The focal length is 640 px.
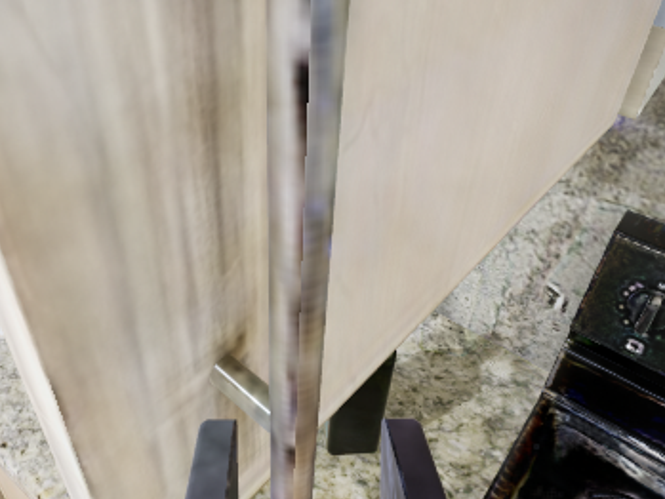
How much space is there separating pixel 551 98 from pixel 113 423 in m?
0.243

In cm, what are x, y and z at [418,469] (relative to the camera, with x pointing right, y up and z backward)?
(1.3, -3.4, -10.4)

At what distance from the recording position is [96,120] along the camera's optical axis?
100mm

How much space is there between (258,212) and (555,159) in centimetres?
25.6

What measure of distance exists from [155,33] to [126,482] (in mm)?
117

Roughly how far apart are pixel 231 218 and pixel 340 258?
0.063 meters

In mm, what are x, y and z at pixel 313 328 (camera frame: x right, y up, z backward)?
(-4, -15, -129)

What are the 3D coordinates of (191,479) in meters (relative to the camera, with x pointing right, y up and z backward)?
(-0.022, -0.035, -0.100)

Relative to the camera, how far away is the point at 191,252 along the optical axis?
139 millimetres

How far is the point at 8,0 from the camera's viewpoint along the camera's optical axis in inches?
3.11

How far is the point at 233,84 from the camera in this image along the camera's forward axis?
12.3cm

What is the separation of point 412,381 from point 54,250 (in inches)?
36.39

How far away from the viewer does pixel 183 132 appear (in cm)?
11.8

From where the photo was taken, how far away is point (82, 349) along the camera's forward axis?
12.6 centimetres

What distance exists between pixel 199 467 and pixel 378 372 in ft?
2.244

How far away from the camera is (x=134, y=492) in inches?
6.69

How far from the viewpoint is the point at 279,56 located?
0.088 m

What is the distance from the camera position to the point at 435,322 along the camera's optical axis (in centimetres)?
108.2
